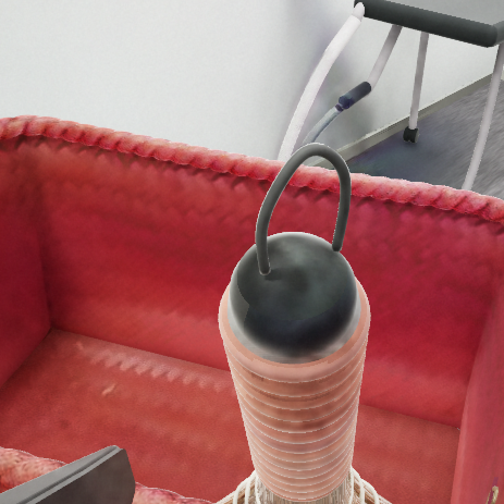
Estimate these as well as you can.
The axial distance from the jaws to the broom is 0.6 centimeters.
For the point at [280, 388] versus the point at [420, 318], the item nearer the tool tip is the point at [280, 388].
For alignment with the broom, the direction of travel is left.
